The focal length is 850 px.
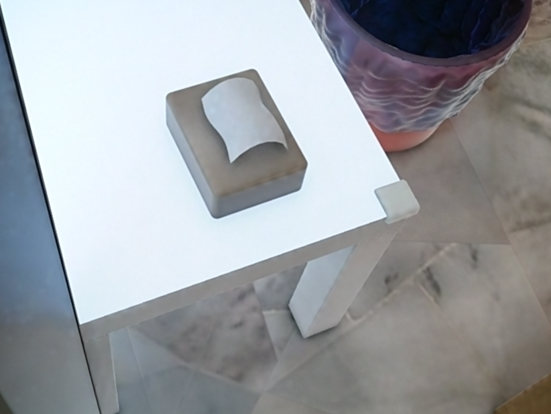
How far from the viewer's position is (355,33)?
0.97 m

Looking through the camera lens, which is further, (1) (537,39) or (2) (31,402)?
(1) (537,39)

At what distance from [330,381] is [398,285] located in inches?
6.31

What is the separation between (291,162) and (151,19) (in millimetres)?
228

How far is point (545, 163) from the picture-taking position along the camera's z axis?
1227 millimetres

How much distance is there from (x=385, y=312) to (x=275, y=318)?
14.4cm

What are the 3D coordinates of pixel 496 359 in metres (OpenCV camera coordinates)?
(0.282, 0.195, 1.083)

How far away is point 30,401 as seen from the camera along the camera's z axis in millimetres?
336

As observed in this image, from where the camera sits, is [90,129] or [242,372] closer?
[90,129]

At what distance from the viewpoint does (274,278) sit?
1.10m

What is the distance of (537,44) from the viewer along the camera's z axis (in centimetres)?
132.5

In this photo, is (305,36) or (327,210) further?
(305,36)

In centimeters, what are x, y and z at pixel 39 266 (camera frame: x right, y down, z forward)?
(-10.3, 2.6, 37.4)

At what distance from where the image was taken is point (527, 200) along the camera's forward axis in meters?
1.20

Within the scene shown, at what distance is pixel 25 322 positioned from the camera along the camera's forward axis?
327mm

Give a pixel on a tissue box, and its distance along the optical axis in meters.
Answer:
(245, 124), 0.692 meters

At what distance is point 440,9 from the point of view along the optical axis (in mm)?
1186

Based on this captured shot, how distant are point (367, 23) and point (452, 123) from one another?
0.19 m
